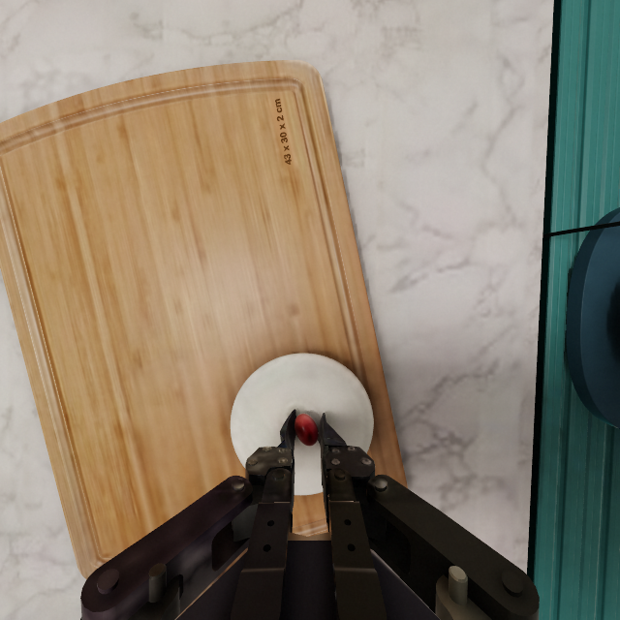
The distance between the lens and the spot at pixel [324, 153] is 217 mm.
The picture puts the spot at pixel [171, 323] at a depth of 221 mm.
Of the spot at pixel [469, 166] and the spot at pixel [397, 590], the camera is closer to the spot at pixel [397, 590].
